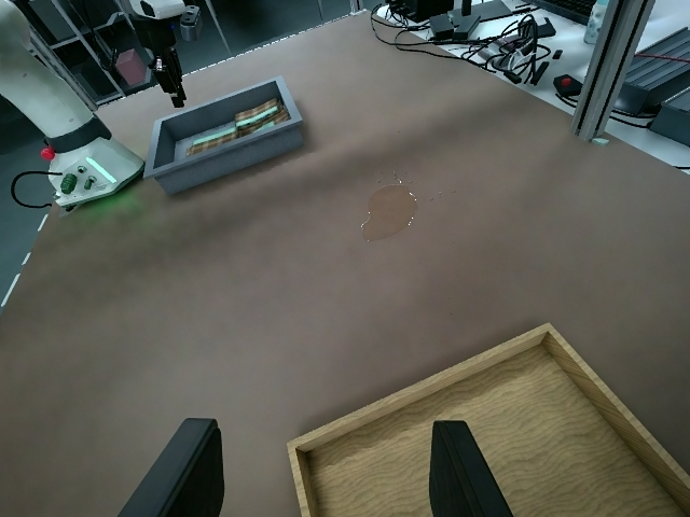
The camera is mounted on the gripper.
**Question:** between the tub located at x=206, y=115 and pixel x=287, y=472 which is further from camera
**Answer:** The tub located at x=206, y=115.

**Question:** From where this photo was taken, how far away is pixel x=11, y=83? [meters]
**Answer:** That's 0.62 meters.

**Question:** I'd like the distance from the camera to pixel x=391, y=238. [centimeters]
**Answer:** About 55 centimeters.

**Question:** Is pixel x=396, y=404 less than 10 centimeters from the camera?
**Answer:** No.

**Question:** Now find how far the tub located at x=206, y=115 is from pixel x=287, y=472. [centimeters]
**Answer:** About 92 centimeters apart.

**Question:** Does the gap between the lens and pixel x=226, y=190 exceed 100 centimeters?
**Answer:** No.

